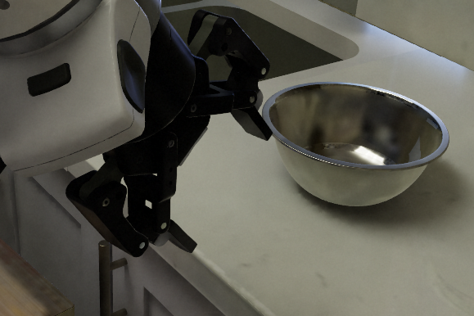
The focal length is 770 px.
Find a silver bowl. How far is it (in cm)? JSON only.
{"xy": [336, 148], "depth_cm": 90.7}
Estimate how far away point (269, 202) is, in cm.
81.2
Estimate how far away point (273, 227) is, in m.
0.775
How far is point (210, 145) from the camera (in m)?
0.903
